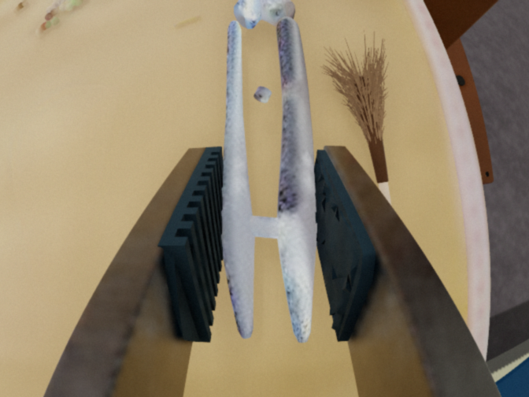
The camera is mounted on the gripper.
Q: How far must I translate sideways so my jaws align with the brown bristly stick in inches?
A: Right by 1.2 in.
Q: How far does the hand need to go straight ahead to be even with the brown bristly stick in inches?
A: 0.6 in.
